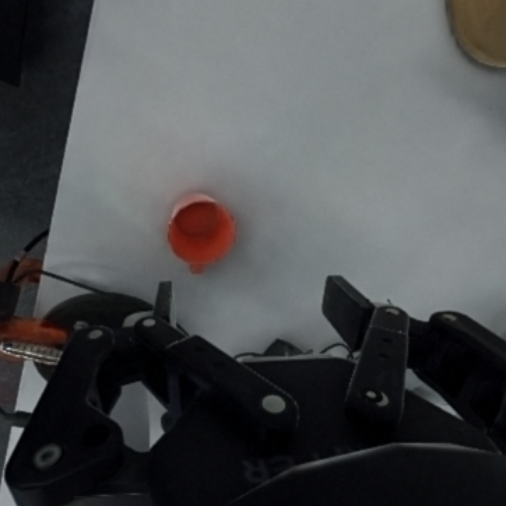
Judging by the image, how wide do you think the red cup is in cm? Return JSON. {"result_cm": 5.9}
